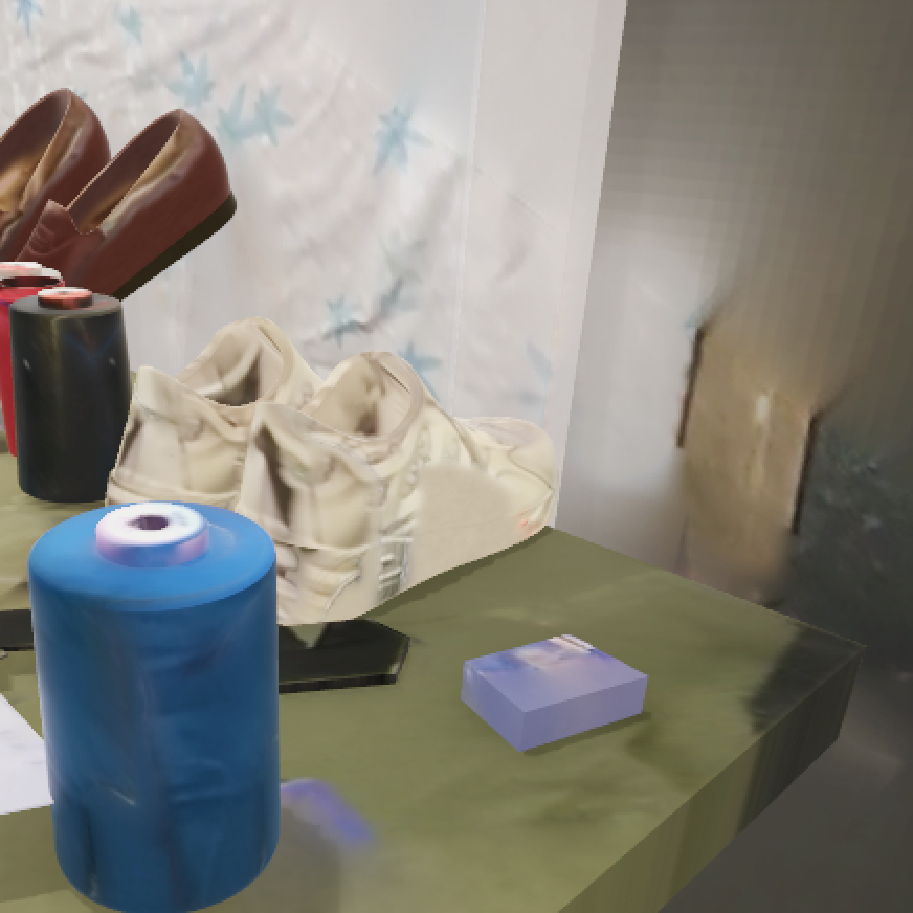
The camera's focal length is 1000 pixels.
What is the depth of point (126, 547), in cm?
26.2
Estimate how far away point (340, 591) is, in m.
0.45
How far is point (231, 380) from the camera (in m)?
0.56
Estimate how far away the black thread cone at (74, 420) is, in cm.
55.0
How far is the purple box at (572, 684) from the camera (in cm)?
39.2
